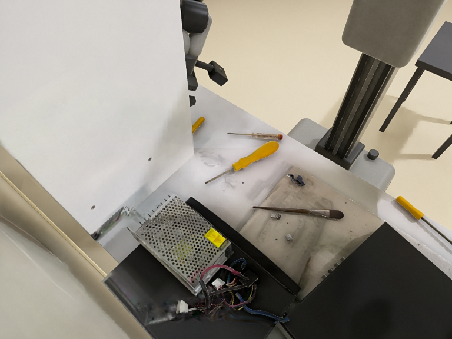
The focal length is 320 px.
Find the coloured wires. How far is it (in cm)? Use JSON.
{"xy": [211, 299], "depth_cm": 48.8}
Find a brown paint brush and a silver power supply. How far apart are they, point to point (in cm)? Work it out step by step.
Brown paint brush: at (338, 216), depth ≈ 61.8 cm
Silver power supply: at (191, 253), depth ≈ 50.9 cm
Offset across the image ≈ 27.6 cm
Depth offset = 61.8 - 50.9 = 10.9 cm
Total distance = sqrt(offset across the image^2 + depth offset^2) = sqrt(27.6^2 + 10.9^2) = 29.7 cm
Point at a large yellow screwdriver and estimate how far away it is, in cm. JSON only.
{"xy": [260, 151], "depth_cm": 68.8}
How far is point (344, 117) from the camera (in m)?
1.12
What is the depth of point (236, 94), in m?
1.83
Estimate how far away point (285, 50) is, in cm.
202.9
